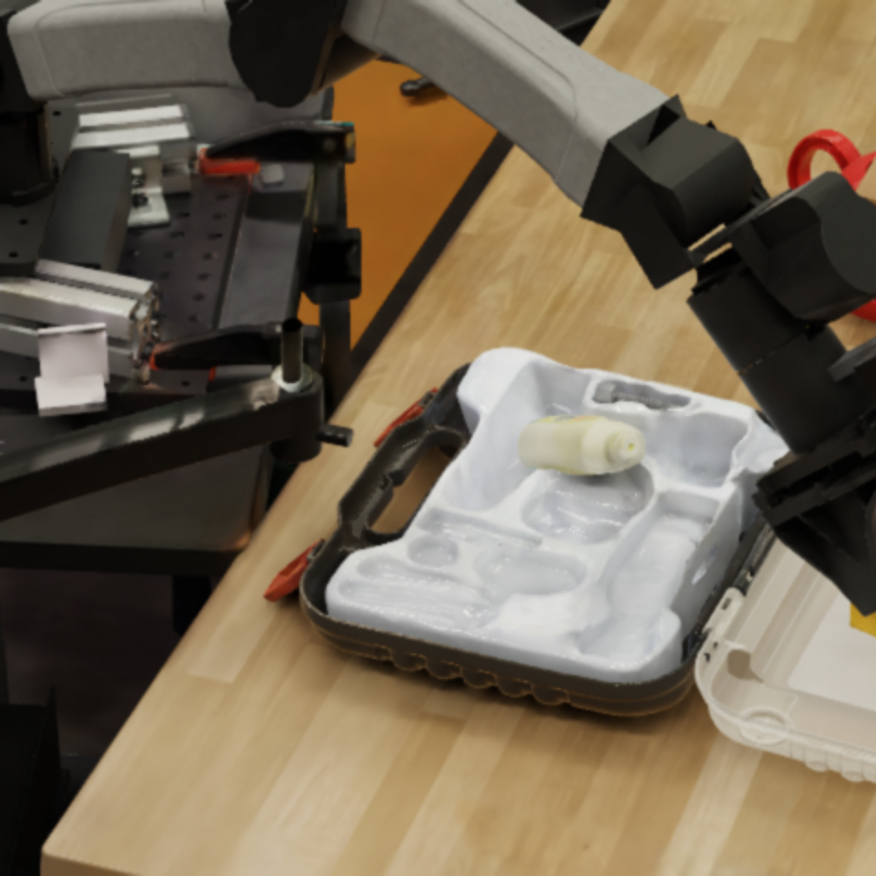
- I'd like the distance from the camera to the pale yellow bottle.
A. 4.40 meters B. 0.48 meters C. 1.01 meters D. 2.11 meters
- D. 2.11 meters
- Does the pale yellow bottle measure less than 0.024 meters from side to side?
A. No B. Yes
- A. No
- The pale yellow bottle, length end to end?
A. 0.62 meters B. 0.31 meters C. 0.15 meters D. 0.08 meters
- D. 0.08 meters
